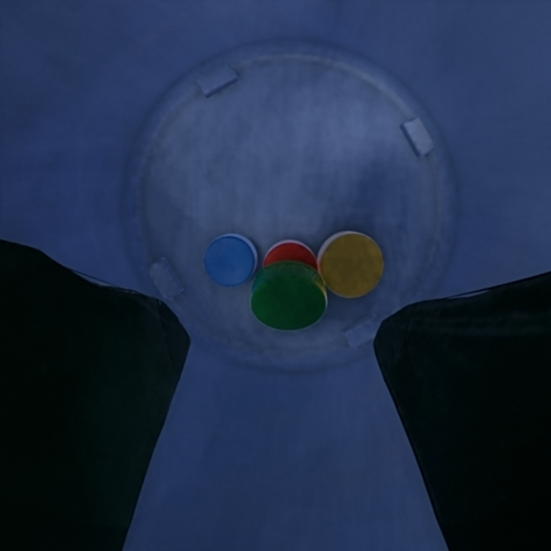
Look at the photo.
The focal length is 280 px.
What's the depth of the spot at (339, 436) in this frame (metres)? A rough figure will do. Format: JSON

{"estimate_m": 0.11}

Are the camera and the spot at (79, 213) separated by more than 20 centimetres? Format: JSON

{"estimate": false}

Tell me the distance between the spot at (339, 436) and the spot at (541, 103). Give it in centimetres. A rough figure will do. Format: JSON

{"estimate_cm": 17}

